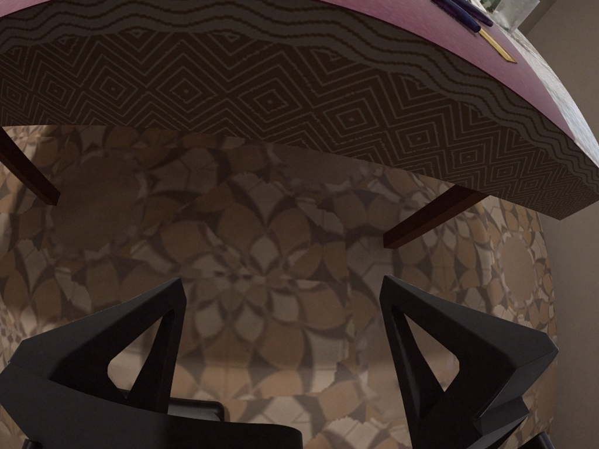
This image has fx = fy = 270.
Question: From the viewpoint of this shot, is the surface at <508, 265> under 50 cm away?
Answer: no

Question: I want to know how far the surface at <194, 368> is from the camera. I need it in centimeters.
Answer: Somewhere near 70.0 cm.

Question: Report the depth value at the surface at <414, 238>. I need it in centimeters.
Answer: I'd say 89.0 cm.

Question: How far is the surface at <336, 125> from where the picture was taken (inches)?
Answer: I'd say 10.2 in.

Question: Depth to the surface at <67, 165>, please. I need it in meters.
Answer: Estimated at 0.801 m.

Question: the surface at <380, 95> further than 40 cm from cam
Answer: no

